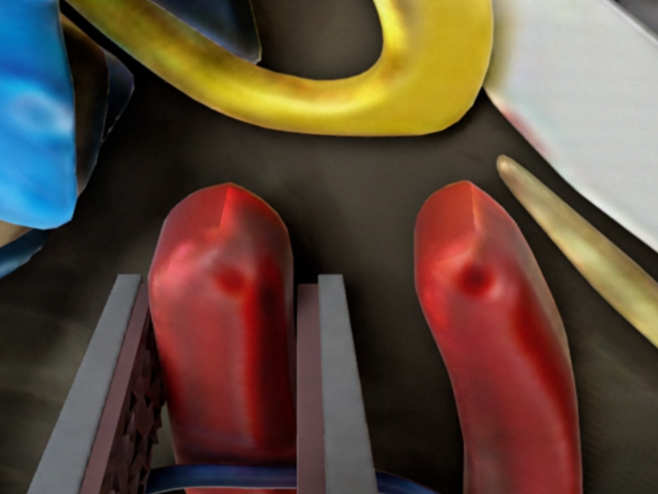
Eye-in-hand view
the spot at (386, 21) depth value (inches) ... 4.0
the spot at (608, 32) distance from viewpoint (inches) ... 4.1
line length the spot at (550, 322) to the spot at (632, 32) (inches) ... 1.4
further back: the spot at (296, 207) or the spot at (632, 32) ... spot at (296, 207)
estimated 3D distance, the spot at (69, 457) to the spot at (608, 32) (inches) ... 3.1
